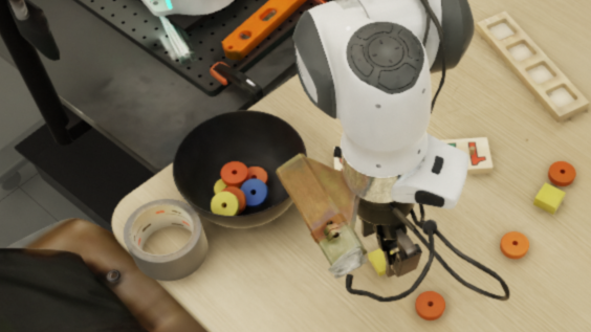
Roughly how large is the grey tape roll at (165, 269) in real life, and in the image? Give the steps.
Physical size: about 10.6 cm
Edges: (148, 202), (185, 277)
Size in the image = sqrt((185 - 148)^2 + (277 - 202)^2) = 84 px
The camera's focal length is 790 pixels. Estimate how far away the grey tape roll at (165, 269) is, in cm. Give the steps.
Distance from the camera = focal length * physical size / size in the image = 790 * 10.6 / 84 = 99.7 cm
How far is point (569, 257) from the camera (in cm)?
102.1
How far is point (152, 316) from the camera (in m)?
1.256
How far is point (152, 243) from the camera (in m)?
1.023
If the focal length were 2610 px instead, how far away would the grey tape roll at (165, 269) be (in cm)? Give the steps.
Distance from the camera = focal length * physical size / size in the image = 2610 * 10.6 / 84 = 329.4 cm
